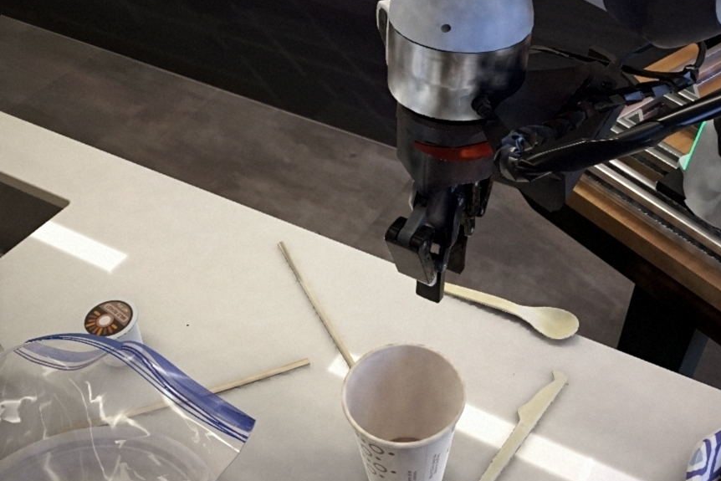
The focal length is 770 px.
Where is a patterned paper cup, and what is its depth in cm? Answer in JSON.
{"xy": [420, 401], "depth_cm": 61.4}
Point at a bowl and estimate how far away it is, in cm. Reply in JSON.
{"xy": [698, 468], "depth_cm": 59.6}
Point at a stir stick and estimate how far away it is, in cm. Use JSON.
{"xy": [306, 289], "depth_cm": 76.6}
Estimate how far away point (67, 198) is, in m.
0.862
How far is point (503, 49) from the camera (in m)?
0.444
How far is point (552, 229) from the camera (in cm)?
209.5
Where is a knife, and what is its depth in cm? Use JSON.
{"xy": [532, 416], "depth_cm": 66.6}
